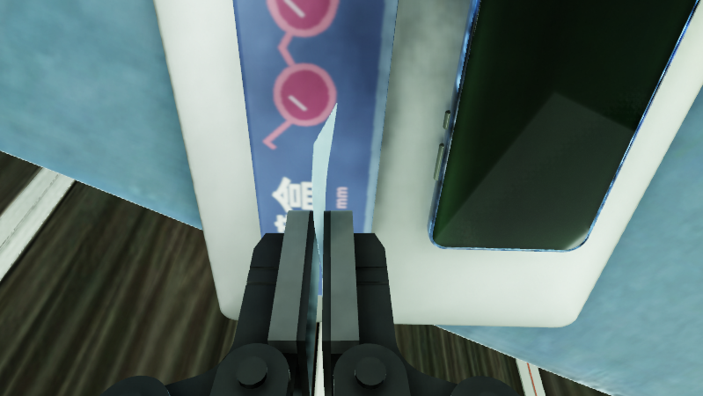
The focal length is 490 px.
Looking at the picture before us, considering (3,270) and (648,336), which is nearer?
(648,336)

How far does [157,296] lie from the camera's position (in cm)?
69.0

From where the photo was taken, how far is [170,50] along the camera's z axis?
182 mm

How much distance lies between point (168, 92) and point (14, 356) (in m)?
0.497

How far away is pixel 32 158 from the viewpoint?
0.760 feet

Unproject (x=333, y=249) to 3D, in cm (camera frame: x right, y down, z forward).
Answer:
(-0.4, 1.1, 10.2)

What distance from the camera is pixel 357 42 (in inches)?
5.60

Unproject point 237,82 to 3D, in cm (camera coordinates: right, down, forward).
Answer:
(-4.5, -4.5, 18.9)

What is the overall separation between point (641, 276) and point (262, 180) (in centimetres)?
22.9

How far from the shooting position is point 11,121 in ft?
0.717

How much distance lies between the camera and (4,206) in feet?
2.014

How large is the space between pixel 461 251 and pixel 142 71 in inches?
6.73

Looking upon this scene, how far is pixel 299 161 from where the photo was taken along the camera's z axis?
0.553 feet

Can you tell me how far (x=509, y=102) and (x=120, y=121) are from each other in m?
0.168

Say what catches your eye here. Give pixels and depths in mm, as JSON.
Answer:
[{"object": "curved strip", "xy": [318, 155], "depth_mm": 93}, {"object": "black smartphone", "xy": [582, 9], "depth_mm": 164}]

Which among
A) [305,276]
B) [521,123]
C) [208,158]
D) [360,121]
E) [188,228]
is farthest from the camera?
[188,228]

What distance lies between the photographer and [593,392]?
3.422 feet

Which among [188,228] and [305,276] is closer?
[305,276]
